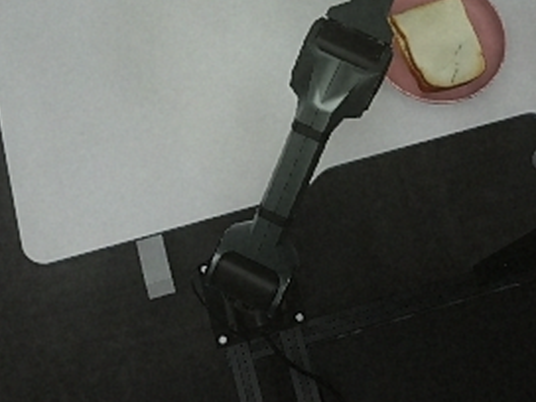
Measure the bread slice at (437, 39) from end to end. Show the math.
Actual span ≈ 13.4 cm
Endpoints: (423, 5), (458, 86)
Span in the image = √((458 − 423)² + (86 − 5)²) = 88 px
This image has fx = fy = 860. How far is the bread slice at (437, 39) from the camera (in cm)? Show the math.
Distance from the camera = focal length × actual span / span in the image = 860 × 13.4 / 88 = 131.0 cm
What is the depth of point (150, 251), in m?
1.91
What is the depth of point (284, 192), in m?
0.95
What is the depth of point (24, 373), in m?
1.84
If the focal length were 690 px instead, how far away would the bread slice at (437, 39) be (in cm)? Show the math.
Distance from the camera = focal length × actual span / span in the image = 690 × 13.4 / 88 = 105.1 cm
